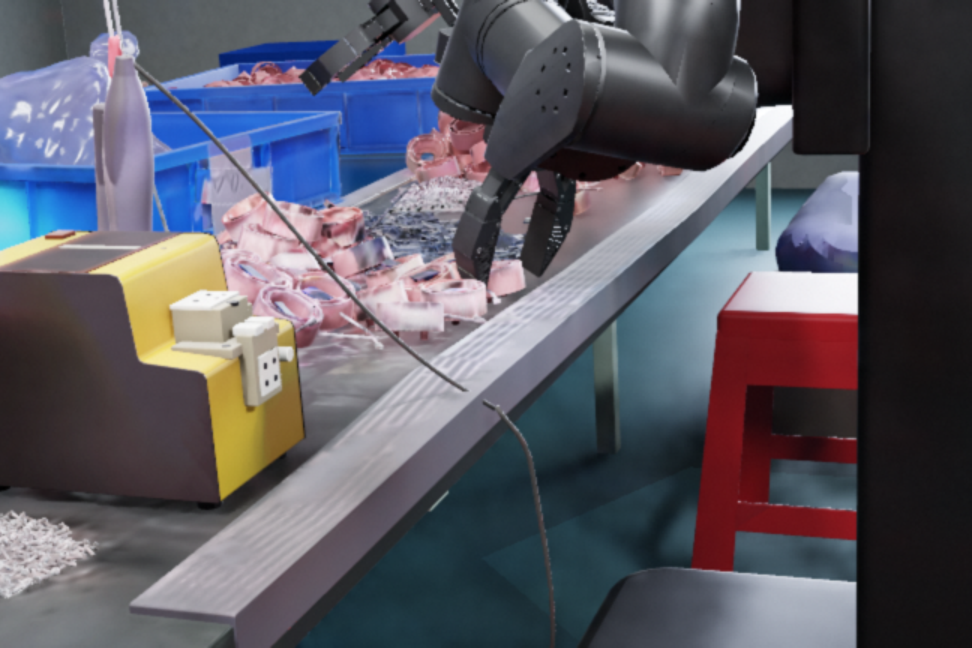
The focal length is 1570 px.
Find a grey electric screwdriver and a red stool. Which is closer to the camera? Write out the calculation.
Grey electric screwdriver: pixel (120, 144), depth ≈ 105.0 cm
Red stool: pixel (797, 333), depth ≈ 229.5 cm
Comparison: 105.0 < 229.5
Closer to the camera: grey electric screwdriver
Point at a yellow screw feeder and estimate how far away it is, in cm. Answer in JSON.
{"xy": [35, 398], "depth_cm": 95.9}
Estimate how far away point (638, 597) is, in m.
1.735
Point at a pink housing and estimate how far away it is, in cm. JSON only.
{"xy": [504, 282], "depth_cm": 138.5}
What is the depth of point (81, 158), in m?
1.697
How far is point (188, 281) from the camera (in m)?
0.986
